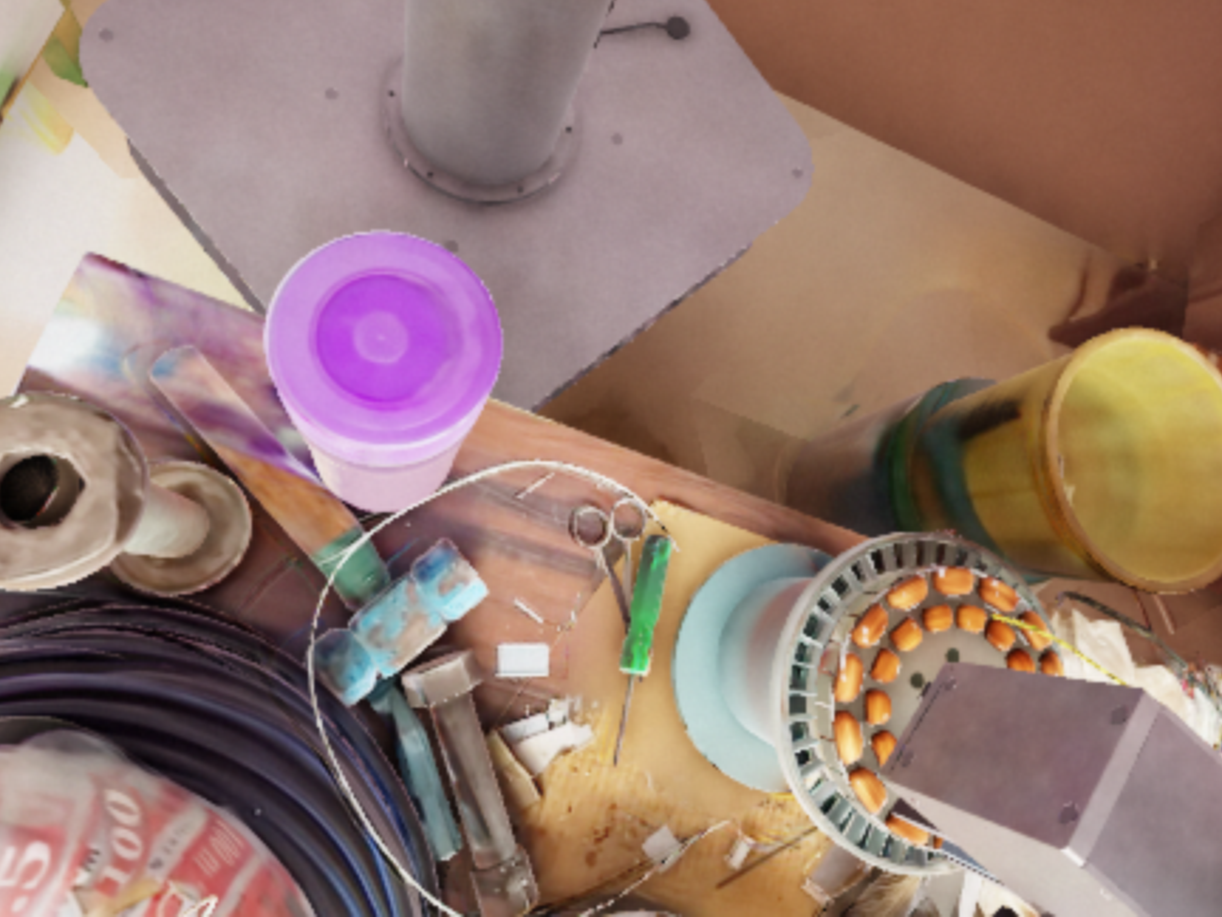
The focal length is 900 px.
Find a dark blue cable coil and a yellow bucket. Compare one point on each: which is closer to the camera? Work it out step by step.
Dark blue cable coil: at (123, 672), depth ≈ 40.2 cm
Yellow bucket: at (1070, 491), depth ≈ 113.8 cm
Compare the depths: 40.2 < 113.8
Closer to the camera: dark blue cable coil
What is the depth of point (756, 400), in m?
1.419
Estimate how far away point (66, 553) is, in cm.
26.8
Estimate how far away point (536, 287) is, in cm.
91.0
